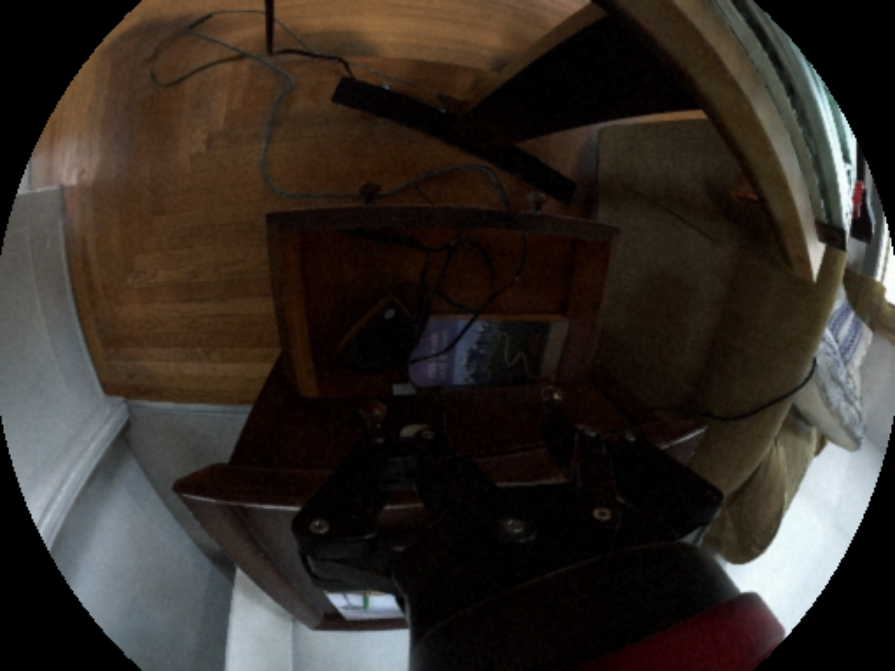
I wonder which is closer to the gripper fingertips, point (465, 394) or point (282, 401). It's point (465, 394) that's closer.
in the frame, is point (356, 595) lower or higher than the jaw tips Point (356, 595) is lower in the frame.
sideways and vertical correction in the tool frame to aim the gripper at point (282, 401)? You'd move 197 mm to the left and 54 mm down.
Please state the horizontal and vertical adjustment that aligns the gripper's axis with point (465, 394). The in-plane displacement from the gripper axis to point (465, 394) amounts to 2 mm to the right and 60 mm down.
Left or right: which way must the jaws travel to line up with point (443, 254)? Pretty sure it's left.
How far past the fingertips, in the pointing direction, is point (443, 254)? Point (443, 254): 222 mm.
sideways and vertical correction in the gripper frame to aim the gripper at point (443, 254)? The in-plane displacement from the gripper axis to point (443, 254) amounts to 22 mm to the left and 96 mm up.
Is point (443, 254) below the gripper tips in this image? No.
